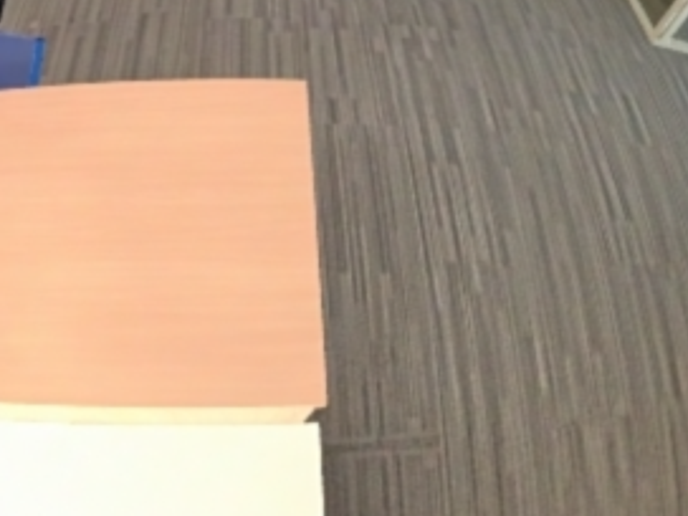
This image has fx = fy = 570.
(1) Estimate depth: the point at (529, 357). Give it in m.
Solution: about 1.59 m
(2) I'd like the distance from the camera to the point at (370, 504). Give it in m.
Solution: about 1.35 m
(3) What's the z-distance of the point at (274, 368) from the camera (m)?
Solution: about 0.57 m
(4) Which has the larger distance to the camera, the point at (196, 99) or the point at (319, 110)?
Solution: the point at (319, 110)
